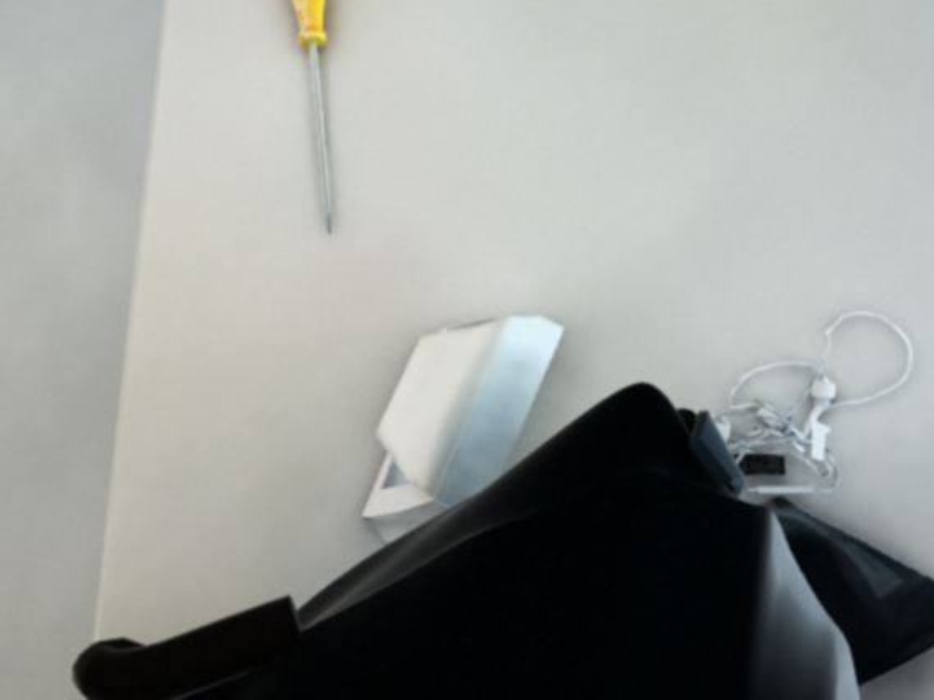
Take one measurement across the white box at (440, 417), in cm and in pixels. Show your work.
True size ≈ 8.4 cm
Opposite edges: (392, 395), (510, 450)
Size in pixels = √((510 - 392)² + (450 - 395)²) = 130 px
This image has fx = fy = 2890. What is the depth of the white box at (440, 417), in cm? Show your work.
Distance = focal length · true size / size in pixels = 2890 · 8.4 / 130 = 186.7 cm
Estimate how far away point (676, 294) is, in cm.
189.6
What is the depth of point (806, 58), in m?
1.999
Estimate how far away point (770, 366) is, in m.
1.865
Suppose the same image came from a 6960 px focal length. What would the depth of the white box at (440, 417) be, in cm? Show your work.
Distance = focal length · true size / size in pixels = 6960 · 8.4 / 130 = 449.7 cm
